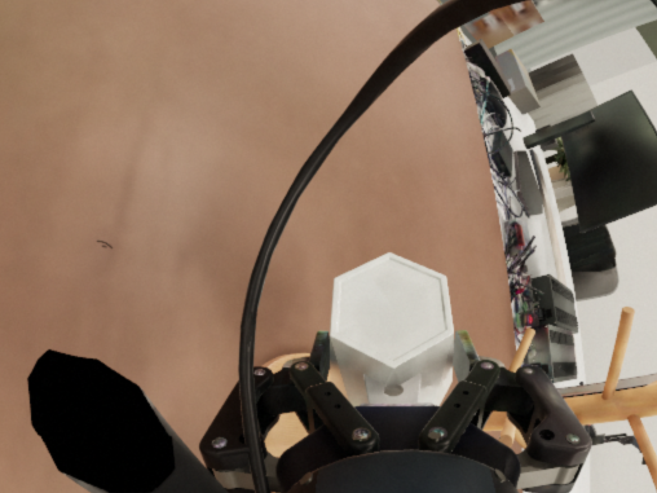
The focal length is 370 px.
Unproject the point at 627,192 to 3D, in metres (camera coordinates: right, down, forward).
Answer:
(0.782, -0.165, 0.759)

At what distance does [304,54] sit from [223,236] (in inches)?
11.65

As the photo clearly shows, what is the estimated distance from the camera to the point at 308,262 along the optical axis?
0.375 metres

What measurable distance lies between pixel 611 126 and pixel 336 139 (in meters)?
1.216

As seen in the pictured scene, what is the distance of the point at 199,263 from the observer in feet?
0.979

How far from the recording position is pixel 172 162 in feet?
1.003

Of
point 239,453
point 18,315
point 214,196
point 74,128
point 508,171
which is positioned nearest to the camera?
point 239,453

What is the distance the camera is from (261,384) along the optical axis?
0.496 feet

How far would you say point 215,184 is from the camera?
32.9cm

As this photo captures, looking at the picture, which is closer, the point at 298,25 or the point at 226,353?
the point at 226,353

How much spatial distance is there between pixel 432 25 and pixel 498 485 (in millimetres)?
119

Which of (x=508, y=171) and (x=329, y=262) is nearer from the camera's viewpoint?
(x=329, y=262)

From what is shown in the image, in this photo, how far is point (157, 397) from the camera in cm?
24.1

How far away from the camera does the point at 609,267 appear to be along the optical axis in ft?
4.837

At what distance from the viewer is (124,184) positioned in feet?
0.891

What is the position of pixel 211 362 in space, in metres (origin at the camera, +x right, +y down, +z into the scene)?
(-0.095, 0.090, 0.278)

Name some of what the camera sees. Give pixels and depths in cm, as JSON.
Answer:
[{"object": "wooden rack", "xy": [616, 410], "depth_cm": 19.8}]

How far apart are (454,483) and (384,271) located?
0.126 meters
